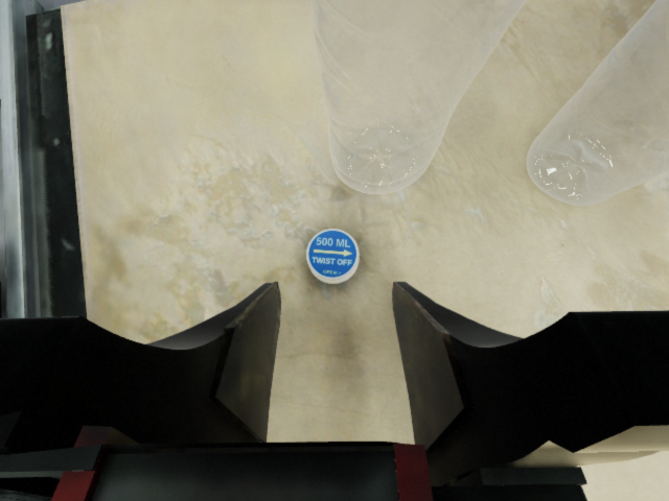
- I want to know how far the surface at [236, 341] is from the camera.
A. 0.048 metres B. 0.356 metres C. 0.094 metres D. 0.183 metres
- C. 0.094 metres
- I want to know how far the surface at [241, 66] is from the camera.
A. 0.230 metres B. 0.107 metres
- A. 0.230 metres
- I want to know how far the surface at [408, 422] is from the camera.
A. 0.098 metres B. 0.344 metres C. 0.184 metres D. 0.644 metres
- C. 0.184 metres
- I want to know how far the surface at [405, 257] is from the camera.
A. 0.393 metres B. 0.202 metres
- B. 0.202 metres
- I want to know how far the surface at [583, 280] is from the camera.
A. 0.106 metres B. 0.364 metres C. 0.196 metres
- C. 0.196 metres
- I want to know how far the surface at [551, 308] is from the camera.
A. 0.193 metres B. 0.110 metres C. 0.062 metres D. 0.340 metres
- A. 0.193 metres
